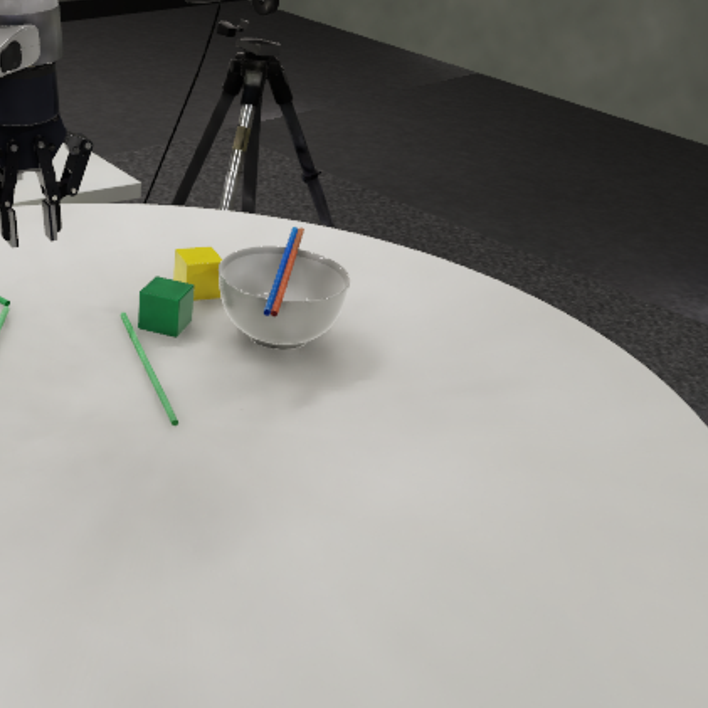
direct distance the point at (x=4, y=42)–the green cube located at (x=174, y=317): 0.43 m
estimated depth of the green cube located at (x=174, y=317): 1.40 m
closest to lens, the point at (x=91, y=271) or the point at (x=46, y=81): The point at (x=46, y=81)
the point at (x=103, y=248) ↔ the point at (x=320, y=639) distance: 0.79 m
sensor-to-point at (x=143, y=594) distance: 1.00 m
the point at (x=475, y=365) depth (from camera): 1.45 m
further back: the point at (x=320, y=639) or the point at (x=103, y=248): The point at (x=103, y=248)
